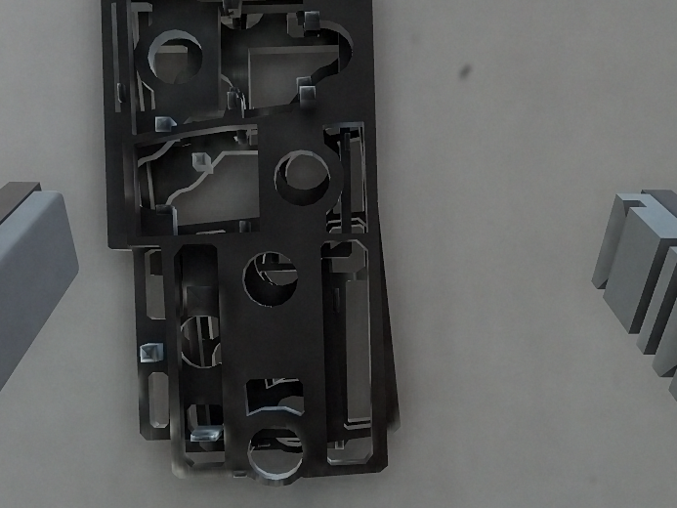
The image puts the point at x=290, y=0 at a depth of 12 centimetres.
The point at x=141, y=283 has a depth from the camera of 12 centimetres.
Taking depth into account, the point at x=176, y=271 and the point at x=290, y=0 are 5 centimetres apart.
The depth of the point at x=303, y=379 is 11 centimetres.
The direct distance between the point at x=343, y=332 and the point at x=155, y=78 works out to 6 centimetres.
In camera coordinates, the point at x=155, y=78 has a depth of 12 centimetres.
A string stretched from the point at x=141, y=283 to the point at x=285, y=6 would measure 6 centimetres.
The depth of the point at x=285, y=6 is 12 centimetres.
